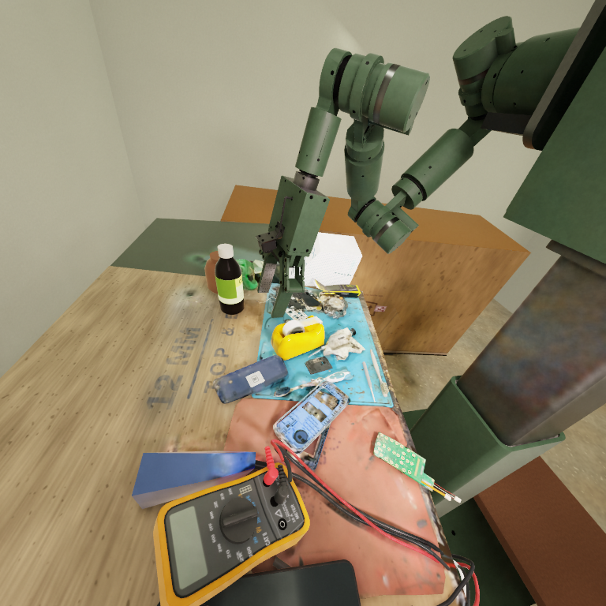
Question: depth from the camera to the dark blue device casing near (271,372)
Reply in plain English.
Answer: Estimated at 46.3 cm.

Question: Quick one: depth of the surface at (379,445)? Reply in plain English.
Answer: Estimated at 38.4 cm.

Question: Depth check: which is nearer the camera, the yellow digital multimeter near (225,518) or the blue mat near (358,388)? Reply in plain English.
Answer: The yellow digital multimeter is closer.

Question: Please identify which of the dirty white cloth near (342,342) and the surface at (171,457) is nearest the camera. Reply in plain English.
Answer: The surface at (171,457) is closer to the camera.

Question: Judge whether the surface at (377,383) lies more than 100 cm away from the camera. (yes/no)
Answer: No.

